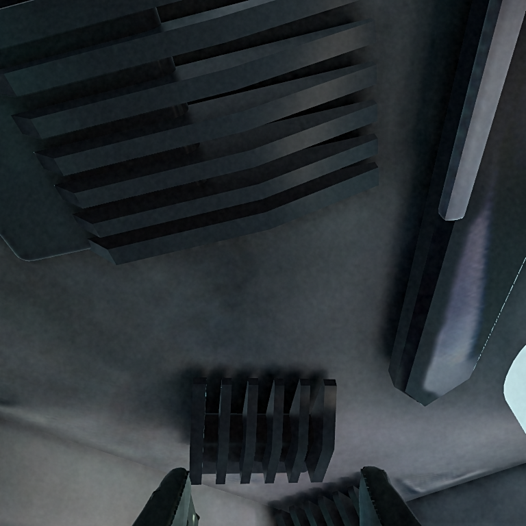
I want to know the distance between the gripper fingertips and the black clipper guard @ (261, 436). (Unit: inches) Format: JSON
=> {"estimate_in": 0.6}
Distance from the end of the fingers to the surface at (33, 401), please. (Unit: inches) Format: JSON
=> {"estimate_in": 2.6}
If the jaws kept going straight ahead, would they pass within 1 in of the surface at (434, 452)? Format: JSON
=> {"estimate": false}
